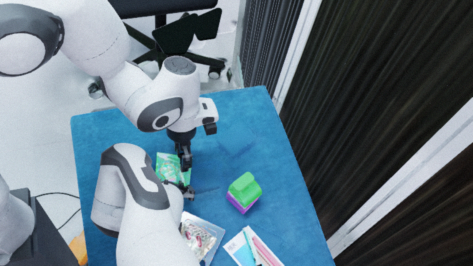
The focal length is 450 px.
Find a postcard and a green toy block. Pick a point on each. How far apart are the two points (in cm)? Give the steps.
Postcard: pixel (238, 244), depth: about 114.9 cm
Green toy block: pixel (246, 189), depth: about 115.1 cm
Gap in the image plane: about 13.9 cm
Depth gap = 115.1 - 114.9 = 0.2 cm
Distance = sqrt(gap in the image plane^2 + depth gap^2) = sqrt(13.9^2 + 0.2^2) = 13.9 cm
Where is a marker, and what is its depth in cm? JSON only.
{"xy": [255, 257], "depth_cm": 112.1}
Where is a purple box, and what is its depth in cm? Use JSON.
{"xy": [238, 207], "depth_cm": 117.8}
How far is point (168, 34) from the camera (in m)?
1.71
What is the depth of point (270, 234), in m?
1.17
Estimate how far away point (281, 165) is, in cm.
127.6
